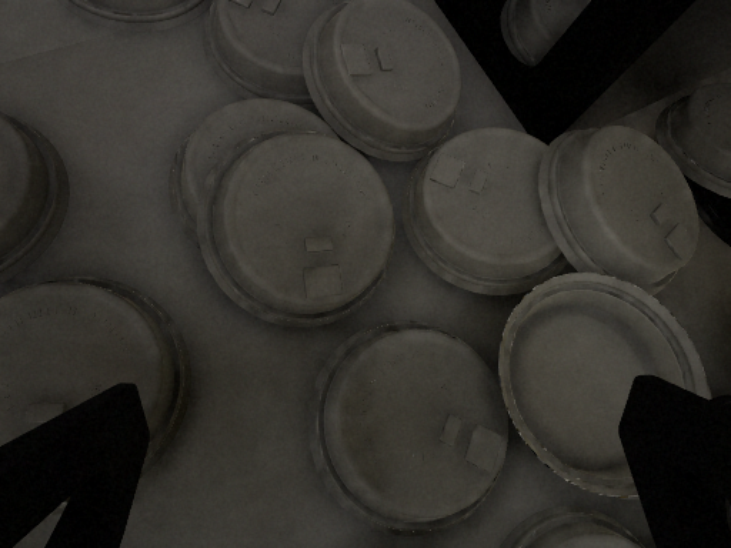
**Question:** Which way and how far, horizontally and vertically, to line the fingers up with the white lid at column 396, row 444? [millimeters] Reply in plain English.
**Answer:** Needs 8 mm right and 79 mm down to point at the white lid at column 396, row 444.

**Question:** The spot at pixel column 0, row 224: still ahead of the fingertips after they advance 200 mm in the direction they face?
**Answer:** No.

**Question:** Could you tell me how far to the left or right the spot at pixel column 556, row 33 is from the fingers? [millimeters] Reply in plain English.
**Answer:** Roughly 93 mm right for the spot at pixel column 556, row 33.

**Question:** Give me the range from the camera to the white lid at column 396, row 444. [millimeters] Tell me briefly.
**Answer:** Estimated at 188 mm.

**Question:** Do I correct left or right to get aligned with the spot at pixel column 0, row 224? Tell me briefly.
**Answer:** left

